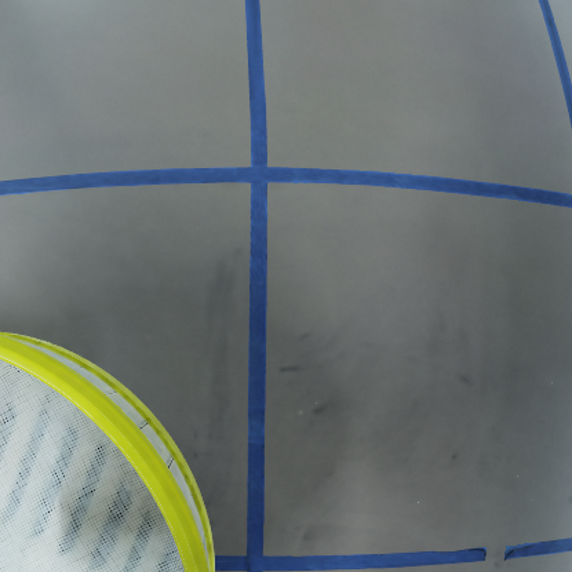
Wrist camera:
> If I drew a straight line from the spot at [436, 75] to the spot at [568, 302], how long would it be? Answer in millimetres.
approximately 178 mm
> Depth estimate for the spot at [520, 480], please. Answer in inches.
approximately 12.5 in
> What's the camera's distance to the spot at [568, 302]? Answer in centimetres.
approximately 33.7 cm
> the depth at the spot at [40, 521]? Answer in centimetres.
approximately 18.6 cm
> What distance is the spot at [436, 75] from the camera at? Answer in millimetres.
approximately 353 mm
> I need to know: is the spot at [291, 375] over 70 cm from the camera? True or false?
false
